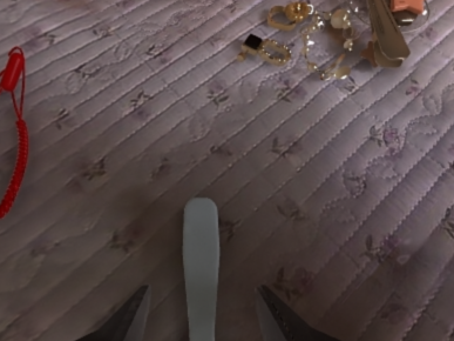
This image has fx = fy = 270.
[INFO] the metallic hair clip @ (x=388, y=44) horizontal offset from tool tip: right 98 mm
[INFO] fingertip-to-gold earring @ (x=298, y=6) distance: 173 mm
[INFO] jaw tip to the surface at (x=374, y=61) distance: 153 mm
[INFO] gripper line to the metallic hair clip @ (x=388, y=44), vertical (wrist cam): up 99 mm
[INFO] TCP advance needed to reach the metallic hair clip @ (x=388, y=44): 69 mm
